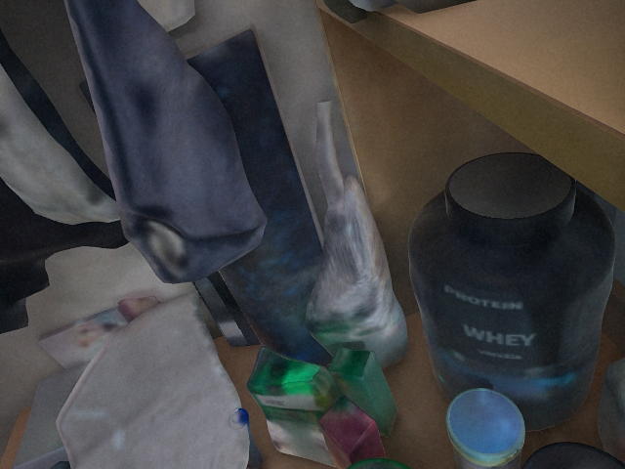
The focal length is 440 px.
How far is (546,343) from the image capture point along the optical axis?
397mm

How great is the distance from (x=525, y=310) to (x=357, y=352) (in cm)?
19.5

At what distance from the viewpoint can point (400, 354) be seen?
23.99 inches

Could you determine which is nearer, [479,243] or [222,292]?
[479,243]

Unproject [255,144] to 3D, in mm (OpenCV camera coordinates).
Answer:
(-56, -89, 430)

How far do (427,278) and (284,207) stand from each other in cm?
17.0

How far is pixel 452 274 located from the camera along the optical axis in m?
0.405

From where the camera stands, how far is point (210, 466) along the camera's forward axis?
1.621ft

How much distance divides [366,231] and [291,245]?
9.0 cm

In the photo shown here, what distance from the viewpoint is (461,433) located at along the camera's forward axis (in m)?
0.407

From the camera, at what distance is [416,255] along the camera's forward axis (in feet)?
1.474

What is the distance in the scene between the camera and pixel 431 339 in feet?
1.665

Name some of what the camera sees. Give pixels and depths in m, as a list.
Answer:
- translucent plastic bag (345,306): 0.512 m
- tub (481,427): 0.406 m

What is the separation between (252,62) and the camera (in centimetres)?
39.3

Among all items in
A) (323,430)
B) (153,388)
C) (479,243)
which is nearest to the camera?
(479,243)

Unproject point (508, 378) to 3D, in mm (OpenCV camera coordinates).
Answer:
(199, 146, 444)

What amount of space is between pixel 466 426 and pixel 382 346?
158 millimetres

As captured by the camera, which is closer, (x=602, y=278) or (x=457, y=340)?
(x=602, y=278)
